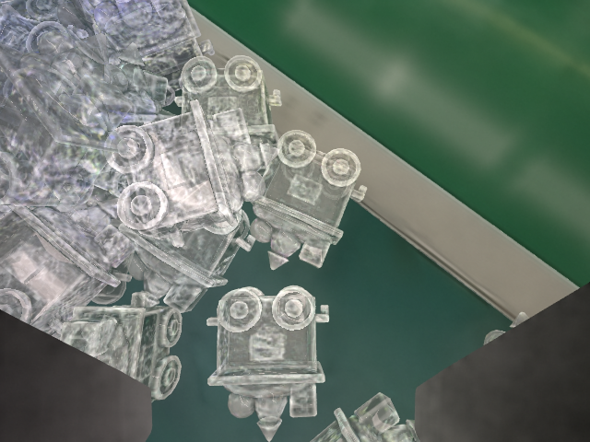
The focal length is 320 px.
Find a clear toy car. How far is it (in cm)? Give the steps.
Location: (257, 371)
Edge pixels: (216, 364), (319, 363)
Apparent size = √((319 - 216)² + (364 - 363)²) = 103 px
True size ≈ 5.0 cm
Depth = focal length · true size / apparent size = 320 · 5.0 / 103 = 15.5 cm
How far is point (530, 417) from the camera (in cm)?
4.3
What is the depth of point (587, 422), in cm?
3.5
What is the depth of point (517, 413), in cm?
4.6
